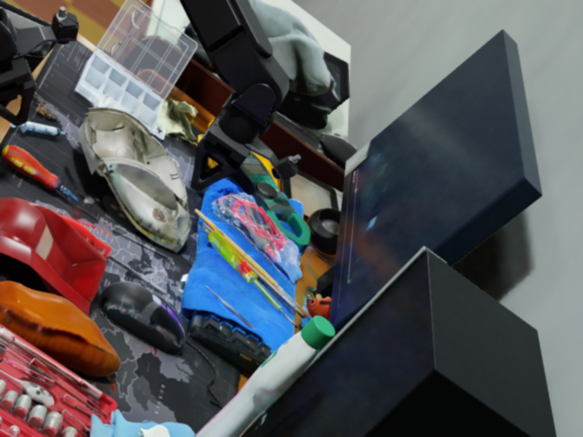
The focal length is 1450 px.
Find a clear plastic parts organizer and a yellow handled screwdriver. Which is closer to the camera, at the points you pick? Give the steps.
Clear plastic parts organizer: pixel (155, 55), depth ~ 223.0 cm
Yellow handled screwdriver: pixel (230, 256), depth ~ 195.7 cm
Compare the depths: 195.7 < 223.0
Closer: yellow handled screwdriver
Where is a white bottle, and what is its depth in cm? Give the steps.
Location: (319, 328)
Edge pixels: (255, 371), (280, 396)
Size in pixels = sqrt((280 - 255)**2 + (396 - 371)**2) = 35 px
True size ~ 3.8 cm
Distance = focal length * true size / size in pixels = 1450 * 3.8 / 35 = 157.4 cm
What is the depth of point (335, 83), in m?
2.549
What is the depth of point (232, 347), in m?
1.827
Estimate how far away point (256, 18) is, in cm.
204.1
